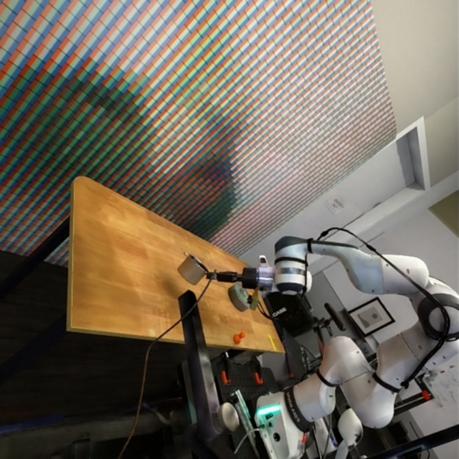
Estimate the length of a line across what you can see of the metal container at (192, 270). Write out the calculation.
Real size: about 8.8 cm
Endpoints: (183, 261), (201, 279)
Size in the image = sqrt((201 - 183)^2 + (279 - 261)^2) = 25 px
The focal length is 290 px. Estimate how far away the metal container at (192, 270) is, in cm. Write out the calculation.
Distance = focal length * real size / size in the image = 290 * 8.8 / 25 = 102.1 cm
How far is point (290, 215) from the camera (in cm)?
209.0
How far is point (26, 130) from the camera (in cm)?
106.7
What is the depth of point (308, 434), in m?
2.09
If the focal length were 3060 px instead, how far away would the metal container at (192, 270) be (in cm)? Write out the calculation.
Distance = focal length * real size / size in the image = 3060 * 8.8 / 25 = 1077.1 cm
